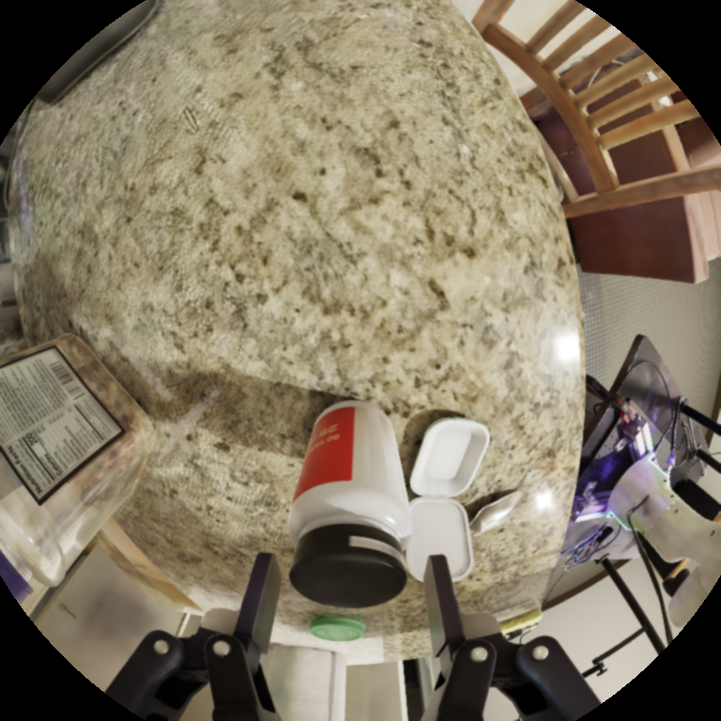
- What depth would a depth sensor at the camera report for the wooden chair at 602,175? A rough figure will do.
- 33 centimetres
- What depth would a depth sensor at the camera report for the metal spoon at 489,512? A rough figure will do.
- 19 centimetres
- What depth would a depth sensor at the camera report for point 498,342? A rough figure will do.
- 16 centimetres
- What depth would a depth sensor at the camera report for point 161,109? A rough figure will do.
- 11 centimetres
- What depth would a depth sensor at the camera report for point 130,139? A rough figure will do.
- 12 centimetres
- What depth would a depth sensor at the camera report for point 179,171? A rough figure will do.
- 13 centimetres
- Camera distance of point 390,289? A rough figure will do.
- 15 centimetres
